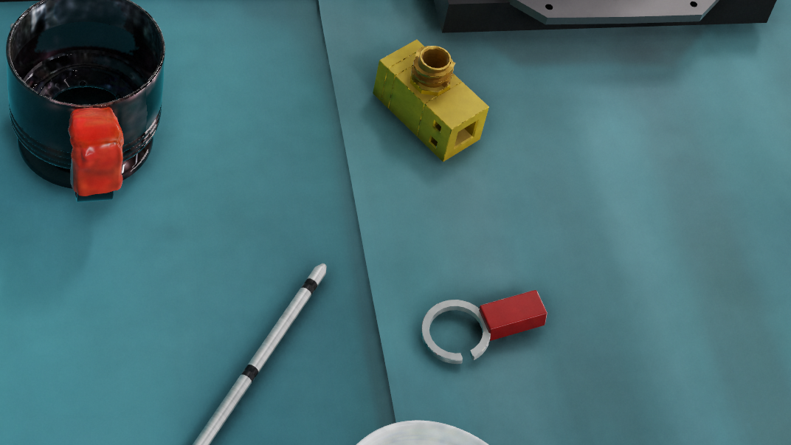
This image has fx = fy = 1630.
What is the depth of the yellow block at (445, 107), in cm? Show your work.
Physical size ≈ 6.2 cm
Endpoints: (391, 53), (478, 140)
Size in pixels = √((478 − 391)² + (140 − 53)²) = 123 px
Depth = focal length × physical size ÷ size in pixels = 1630 × 6.2 ÷ 123 = 82.2 cm
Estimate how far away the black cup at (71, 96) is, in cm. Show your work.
Physical size ≈ 7.1 cm
Endpoints: (8, 96), (162, 96)
Size in pixels = 162 − 8 = 154 px
Depth = focal length × physical size ÷ size in pixels = 1630 × 7.1 ÷ 154 = 75.1 cm
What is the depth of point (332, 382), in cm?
72.6
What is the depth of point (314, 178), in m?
0.804
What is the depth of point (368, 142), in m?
0.822
